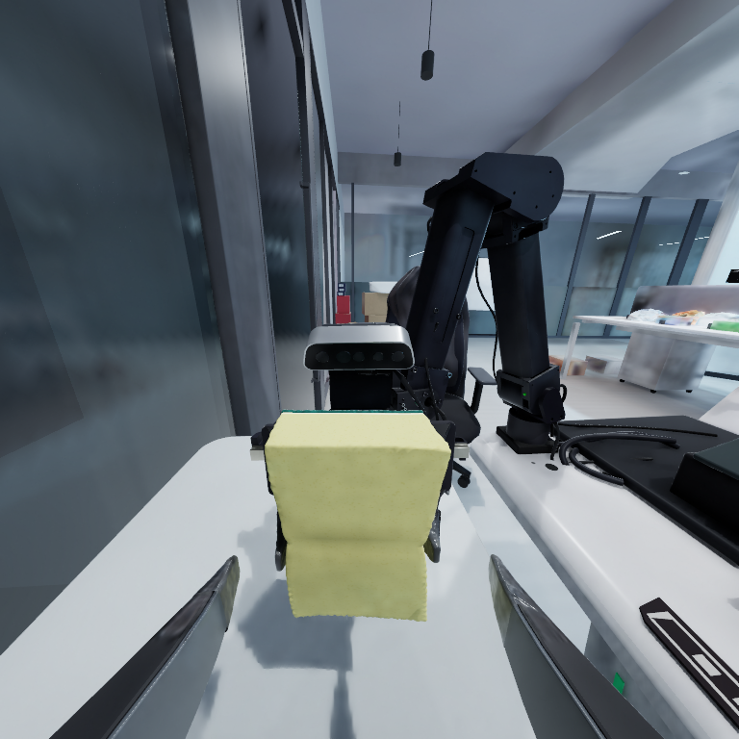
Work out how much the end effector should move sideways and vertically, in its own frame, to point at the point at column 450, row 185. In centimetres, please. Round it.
9 centimetres to the right, 20 centimetres up

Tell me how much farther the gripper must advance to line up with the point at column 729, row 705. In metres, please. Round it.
~0.03 metres

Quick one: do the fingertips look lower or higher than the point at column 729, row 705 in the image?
higher

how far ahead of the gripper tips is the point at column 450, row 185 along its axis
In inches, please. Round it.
~9 inches

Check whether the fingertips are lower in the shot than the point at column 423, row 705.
no

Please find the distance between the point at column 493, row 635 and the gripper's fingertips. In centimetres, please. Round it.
~24 centimetres

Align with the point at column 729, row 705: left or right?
right

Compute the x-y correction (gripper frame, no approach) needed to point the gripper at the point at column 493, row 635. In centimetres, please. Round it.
11 centimetres to the right, 20 centimetres down

